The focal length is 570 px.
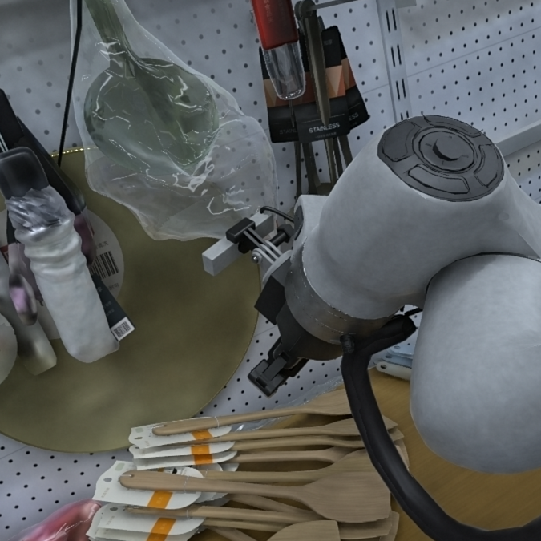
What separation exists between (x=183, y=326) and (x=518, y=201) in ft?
1.91

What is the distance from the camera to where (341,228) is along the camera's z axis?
35.6 centimetres

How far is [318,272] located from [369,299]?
40mm

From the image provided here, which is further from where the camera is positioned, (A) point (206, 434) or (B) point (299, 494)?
(A) point (206, 434)

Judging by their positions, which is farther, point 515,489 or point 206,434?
point 206,434

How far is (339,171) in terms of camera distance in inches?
30.47

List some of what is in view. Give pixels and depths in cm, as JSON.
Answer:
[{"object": "wooden spatula", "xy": [350, 491], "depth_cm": 71.1}, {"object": "hanging skimmer", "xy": [2, 369], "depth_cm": 68.2}, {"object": "steel kitchen utensil", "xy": [321, 52], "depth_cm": 67.2}]

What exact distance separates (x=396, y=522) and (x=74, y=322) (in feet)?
1.50

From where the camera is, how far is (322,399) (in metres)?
0.93

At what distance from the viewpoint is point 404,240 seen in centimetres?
33.0

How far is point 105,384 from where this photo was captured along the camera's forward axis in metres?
0.81

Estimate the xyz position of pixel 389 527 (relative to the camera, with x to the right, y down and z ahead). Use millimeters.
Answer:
(138, 300, 664)

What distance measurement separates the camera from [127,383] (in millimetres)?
824

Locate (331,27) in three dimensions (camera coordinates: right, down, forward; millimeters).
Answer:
(72, -286, 685)

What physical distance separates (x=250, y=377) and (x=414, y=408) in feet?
0.66

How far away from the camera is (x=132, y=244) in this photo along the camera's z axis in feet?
2.51

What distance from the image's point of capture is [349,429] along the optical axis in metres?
0.84
